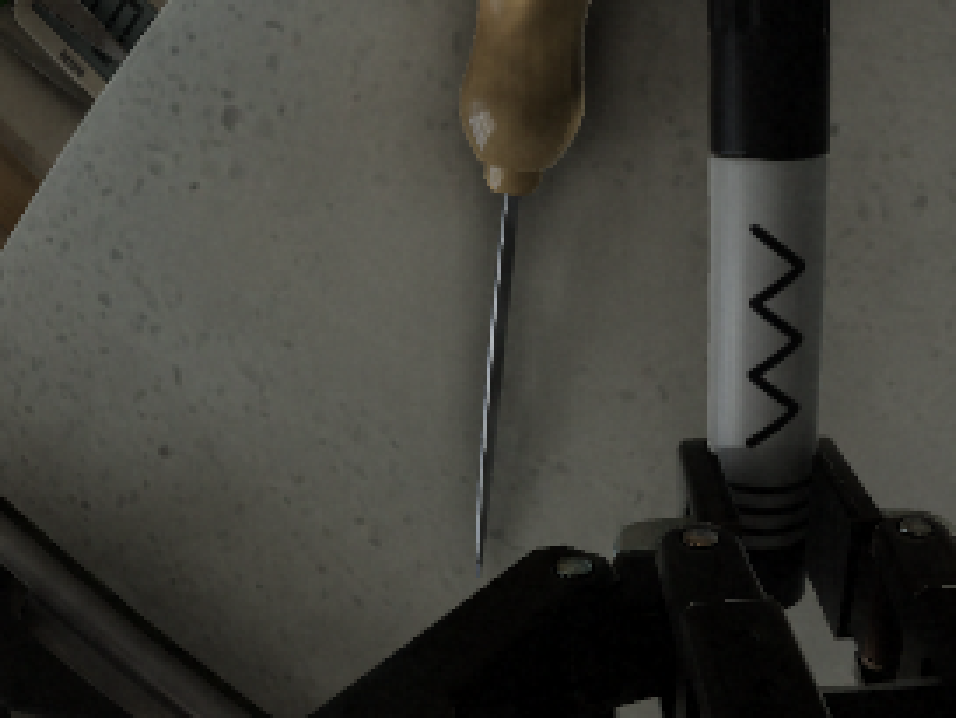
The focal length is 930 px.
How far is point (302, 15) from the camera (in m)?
0.183
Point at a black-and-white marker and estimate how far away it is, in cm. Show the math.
Pixel: (747, 299)
Edges: (707, 380), (822, 383)
Apparent size = sqrt((822 - 707)^2 + (383 - 380)^2) = 115 px
True size ≈ 1.9 cm
Distance = focal length * true size / apparent size = 930 * 1.9 / 115 = 15.4 cm
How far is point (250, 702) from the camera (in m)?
0.257
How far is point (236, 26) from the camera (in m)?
0.184
